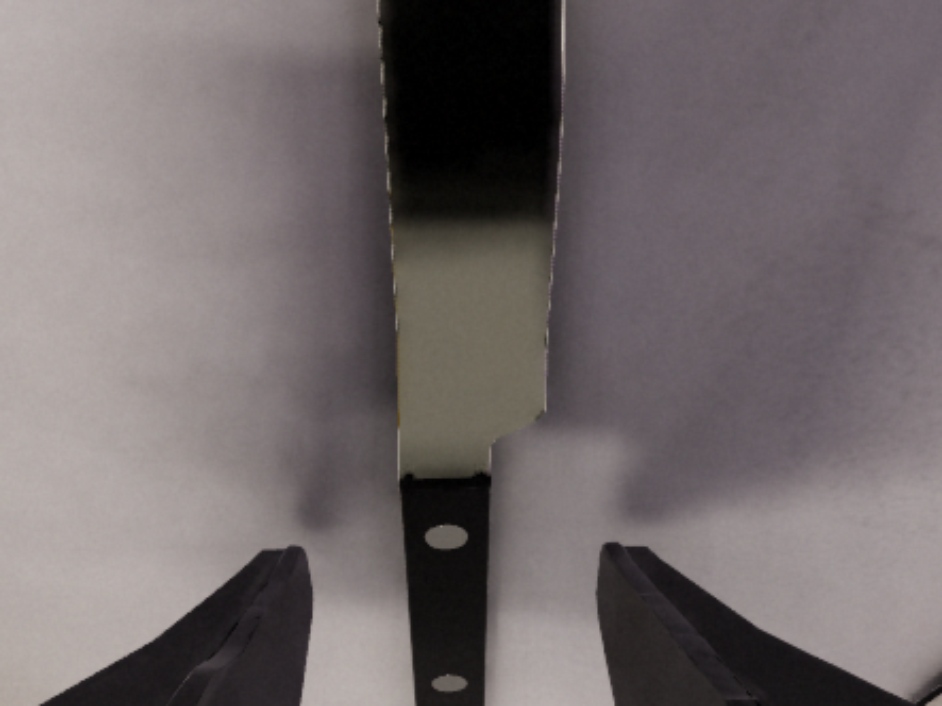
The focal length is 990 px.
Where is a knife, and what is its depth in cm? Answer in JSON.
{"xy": [481, 296], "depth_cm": 11.6}
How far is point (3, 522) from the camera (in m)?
0.156
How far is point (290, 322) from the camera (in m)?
0.124
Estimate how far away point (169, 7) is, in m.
0.095
